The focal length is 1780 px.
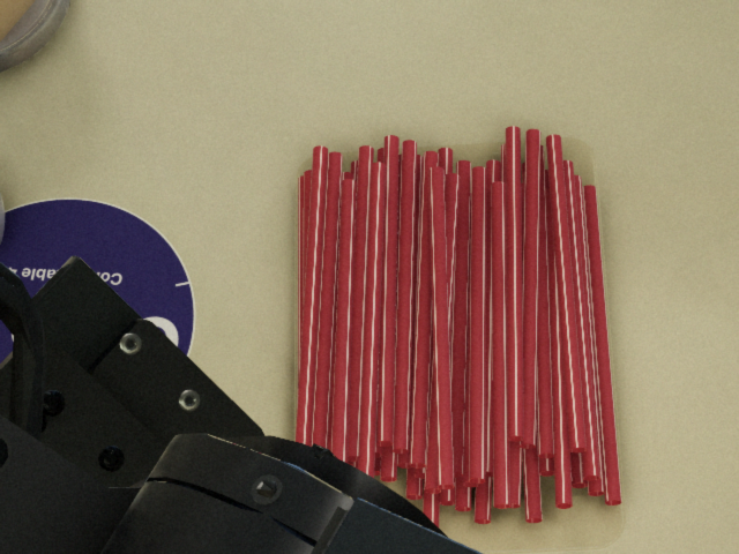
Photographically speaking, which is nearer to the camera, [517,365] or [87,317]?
[87,317]

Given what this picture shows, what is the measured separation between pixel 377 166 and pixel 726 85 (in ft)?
0.505

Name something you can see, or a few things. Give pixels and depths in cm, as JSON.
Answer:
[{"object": "grey holder", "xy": [47, 23], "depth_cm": 78.5}, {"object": "red striped straw", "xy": [306, 352], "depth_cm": 69.4}]

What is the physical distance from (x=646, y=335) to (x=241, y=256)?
0.168 meters

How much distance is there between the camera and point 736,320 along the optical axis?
2.305ft

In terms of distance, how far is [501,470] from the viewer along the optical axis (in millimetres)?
667

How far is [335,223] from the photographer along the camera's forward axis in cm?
72.0

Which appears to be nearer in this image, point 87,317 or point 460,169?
point 87,317

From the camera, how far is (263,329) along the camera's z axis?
722 mm

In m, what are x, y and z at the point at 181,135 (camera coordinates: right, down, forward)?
(-0.081, -0.061, 0.767)

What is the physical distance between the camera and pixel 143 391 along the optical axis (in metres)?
0.431

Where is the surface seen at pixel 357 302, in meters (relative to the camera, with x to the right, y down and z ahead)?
(-0.005, 0.010, 0.700)

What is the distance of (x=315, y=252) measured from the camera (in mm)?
713

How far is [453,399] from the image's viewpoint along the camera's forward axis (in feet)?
2.247

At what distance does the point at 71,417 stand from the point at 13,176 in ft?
1.248

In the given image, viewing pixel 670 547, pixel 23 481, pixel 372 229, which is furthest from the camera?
pixel 372 229

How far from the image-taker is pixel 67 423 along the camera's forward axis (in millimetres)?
404

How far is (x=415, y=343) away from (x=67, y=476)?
415 millimetres
